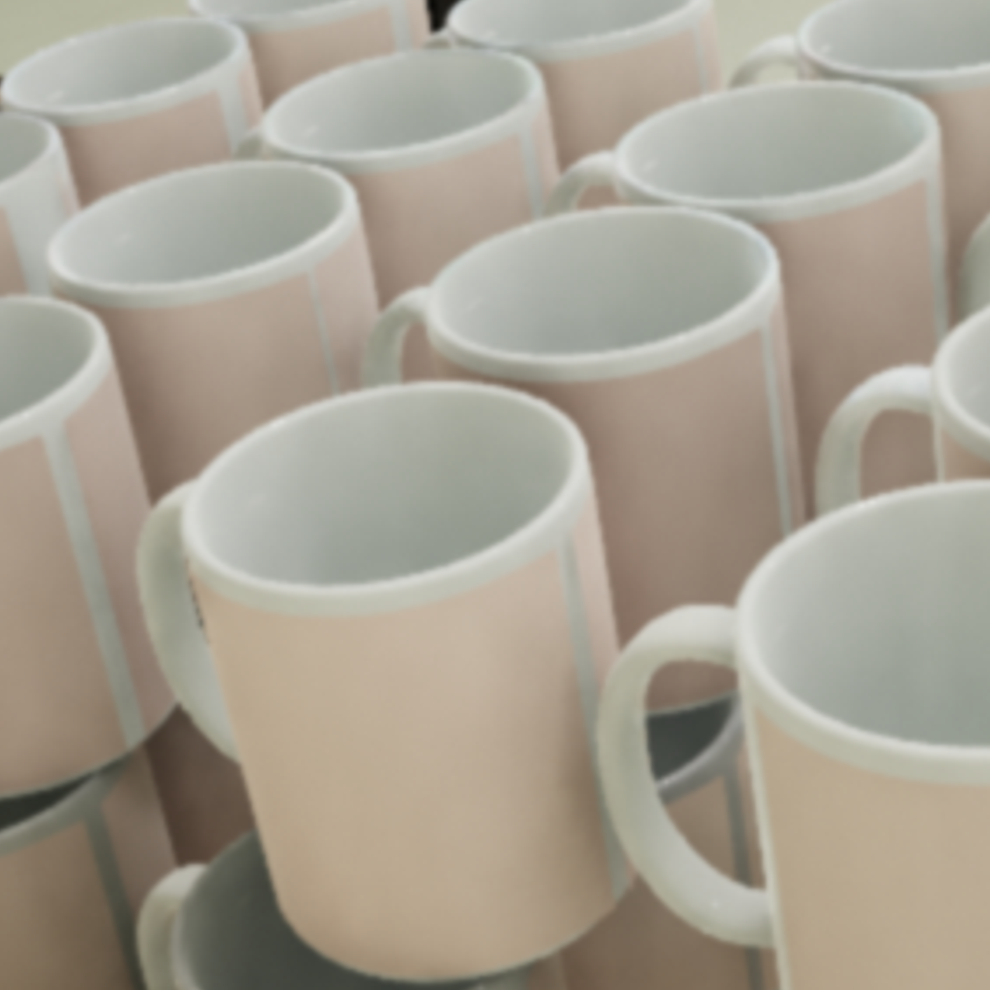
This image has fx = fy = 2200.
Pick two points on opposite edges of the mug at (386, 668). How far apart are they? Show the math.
True size ≈ 12.5 cm
Edge pixels: (344, 396), (435, 982)
Size in the image = √((435 − 344)² + (982 − 396)²) = 593 px
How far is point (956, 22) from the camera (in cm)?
66.4
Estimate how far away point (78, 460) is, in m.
0.509
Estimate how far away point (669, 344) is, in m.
0.477
